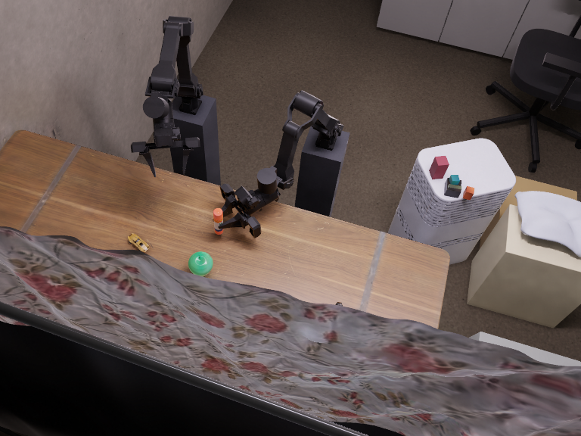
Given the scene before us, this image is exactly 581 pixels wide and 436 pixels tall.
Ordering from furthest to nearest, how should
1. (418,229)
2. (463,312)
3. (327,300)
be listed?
(463,312)
(418,229)
(327,300)

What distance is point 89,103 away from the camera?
238.0cm

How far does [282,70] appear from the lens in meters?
3.45

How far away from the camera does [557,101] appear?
108.05 inches

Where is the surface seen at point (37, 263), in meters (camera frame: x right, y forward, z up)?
(-0.379, 0.870, -0.067)

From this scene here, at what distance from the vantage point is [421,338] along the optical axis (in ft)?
2.61

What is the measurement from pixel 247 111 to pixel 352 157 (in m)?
0.65

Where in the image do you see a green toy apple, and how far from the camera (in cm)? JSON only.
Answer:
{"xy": [202, 260], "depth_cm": 165.4}

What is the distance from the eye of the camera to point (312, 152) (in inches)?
78.55

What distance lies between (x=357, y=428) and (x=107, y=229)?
4.059 feet

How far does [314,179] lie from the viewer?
6.888 feet

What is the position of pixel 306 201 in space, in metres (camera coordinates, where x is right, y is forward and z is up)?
(0.062, 2.222, 0.062)

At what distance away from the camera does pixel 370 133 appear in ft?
10.58

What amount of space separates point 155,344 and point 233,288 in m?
0.36

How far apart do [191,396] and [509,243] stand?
70.66 inches

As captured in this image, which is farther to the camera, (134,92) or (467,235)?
(134,92)

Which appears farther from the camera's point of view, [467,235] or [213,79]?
[213,79]

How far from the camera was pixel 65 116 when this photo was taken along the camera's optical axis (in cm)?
223.2
